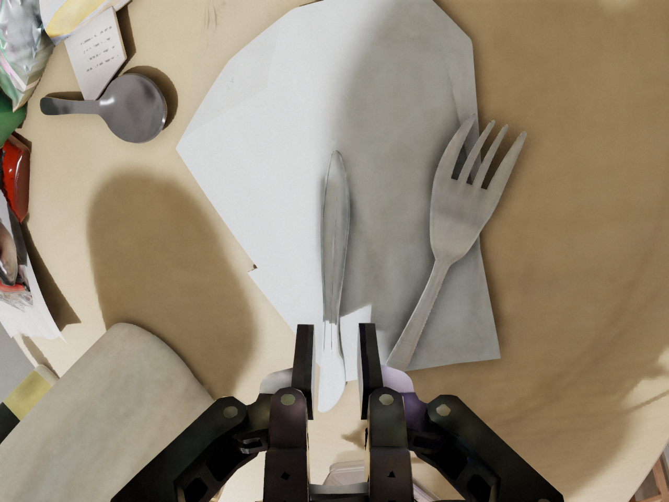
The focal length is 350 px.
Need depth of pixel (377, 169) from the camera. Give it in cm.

Around 12.8 cm

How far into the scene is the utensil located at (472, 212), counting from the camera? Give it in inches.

Around 4.8 in

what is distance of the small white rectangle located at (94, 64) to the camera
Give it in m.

Around 0.130 m

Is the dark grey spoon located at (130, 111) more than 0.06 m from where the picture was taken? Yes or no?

Yes

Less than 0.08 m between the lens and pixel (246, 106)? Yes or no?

No

